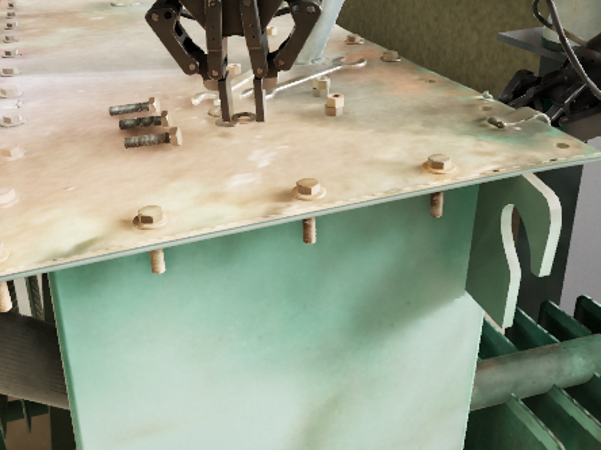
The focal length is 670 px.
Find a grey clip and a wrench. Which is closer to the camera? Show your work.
Grey clip: at (510, 119), depth ≈ 55.4 cm
Wrench: at (336, 65), depth ≈ 71.5 cm
Compare the depths: 55.4 < 71.5
Answer: grey clip
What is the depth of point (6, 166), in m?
0.533
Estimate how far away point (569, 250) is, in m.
1.158
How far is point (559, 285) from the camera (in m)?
1.198
